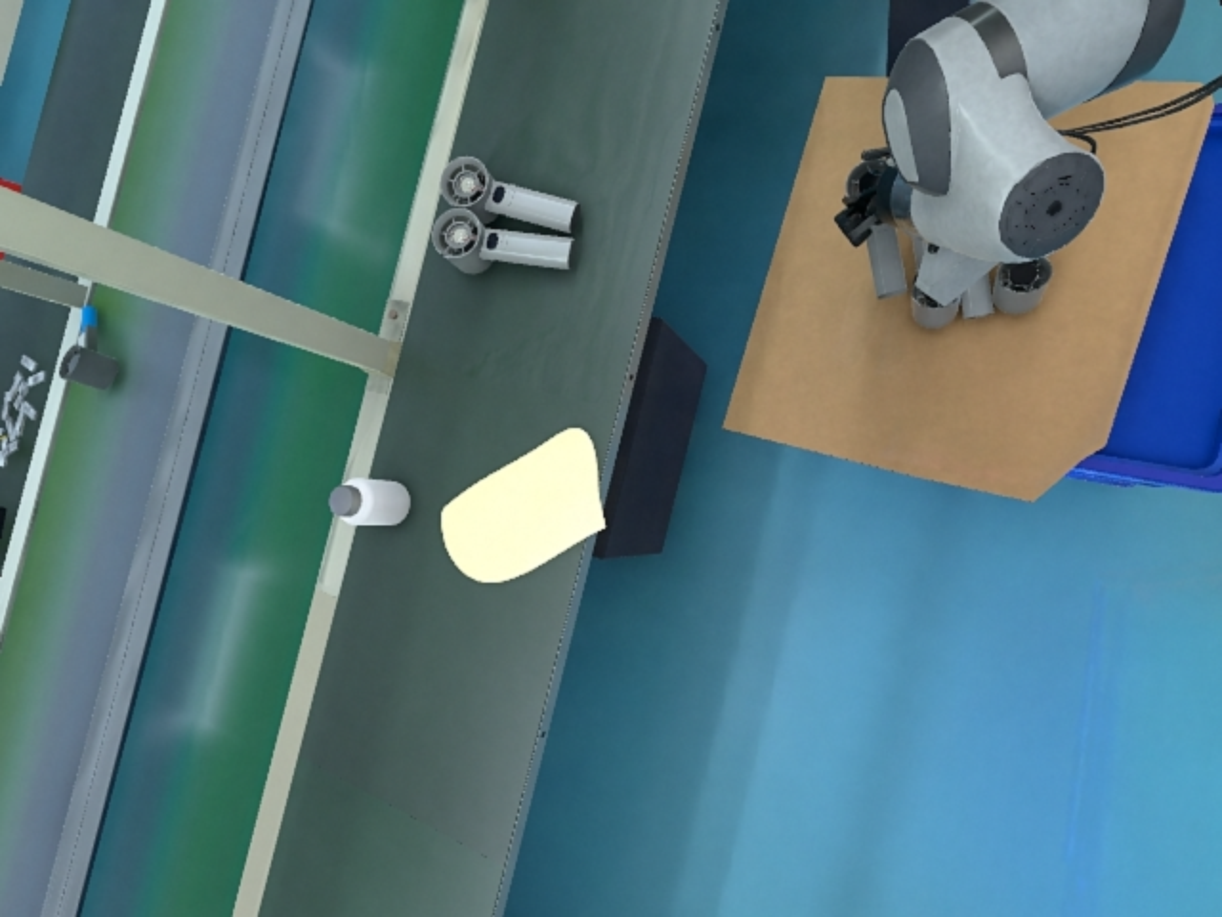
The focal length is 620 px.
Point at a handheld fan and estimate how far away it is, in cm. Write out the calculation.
Pixel: (459, 235)
Edges: (431, 231), (566, 269)
Size in the image = √((566 − 431)² + (269 − 231)²) = 140 px
Physical size ≈ 16.0 cm
Depth = focal length × physical size ÷ size in the image = 620 × 16.0 ÷ 140 = 70.9 cm
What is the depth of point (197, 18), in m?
1.03
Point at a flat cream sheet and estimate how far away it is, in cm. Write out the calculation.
Pixel: (508, 505)
Edges: (503, 468), (553, 555)
Size in the image = √((553 − 503)² + (555 − 468)²) = 100 px
Physical size ≈ 11.6 cm
Depth = focal length × physical size ÷ size in the image = 620 × 11.6 ÷ 100 = 71.9 cm
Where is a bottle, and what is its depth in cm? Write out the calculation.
Pixel: (348, 501)
Edges: (328, 501), (410, 501)
Size in the image = 410 − 328 = 82 px
Physical size ≈ 9.2 cm
Depth = focal length × physical size ÷ size in the image = 620 × 9.2 ÷ 82 = 69.6 cm
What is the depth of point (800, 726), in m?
1.23
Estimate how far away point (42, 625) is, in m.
1.01
